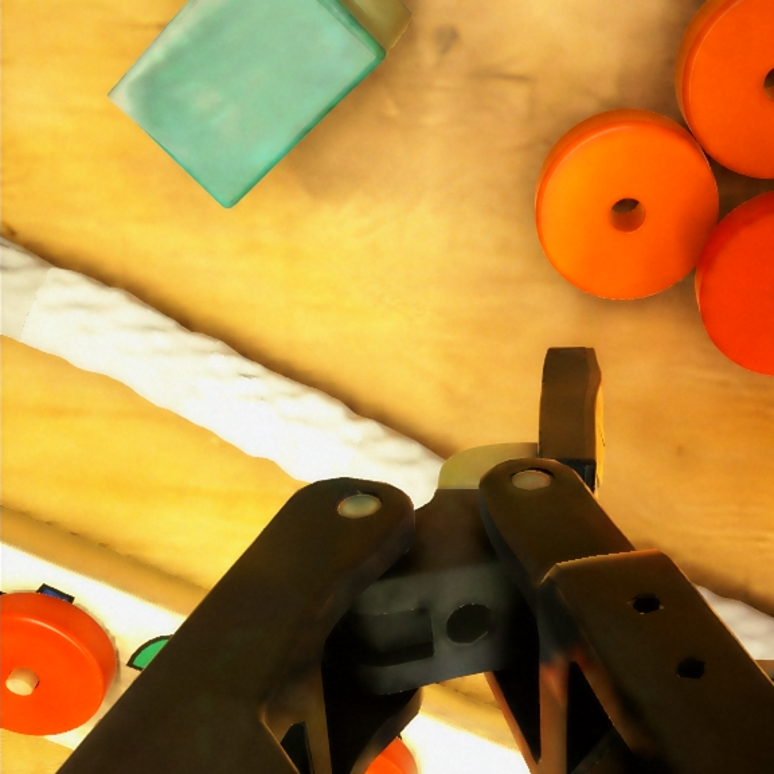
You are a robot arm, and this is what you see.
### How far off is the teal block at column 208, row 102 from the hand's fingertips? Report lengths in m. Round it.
0.10

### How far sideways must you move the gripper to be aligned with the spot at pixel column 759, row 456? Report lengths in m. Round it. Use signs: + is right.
0.02

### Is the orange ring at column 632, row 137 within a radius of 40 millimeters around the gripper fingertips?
No

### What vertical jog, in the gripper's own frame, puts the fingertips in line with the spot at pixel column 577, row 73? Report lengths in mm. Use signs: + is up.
34

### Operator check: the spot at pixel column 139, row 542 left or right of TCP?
left

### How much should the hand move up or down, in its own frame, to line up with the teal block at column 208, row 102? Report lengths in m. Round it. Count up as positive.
0.04

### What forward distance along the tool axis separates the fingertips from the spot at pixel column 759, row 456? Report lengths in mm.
70

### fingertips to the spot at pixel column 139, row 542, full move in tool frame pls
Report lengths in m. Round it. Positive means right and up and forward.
-0.13, -0.08, 0.07

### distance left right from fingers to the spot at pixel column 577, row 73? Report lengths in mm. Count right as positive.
-23

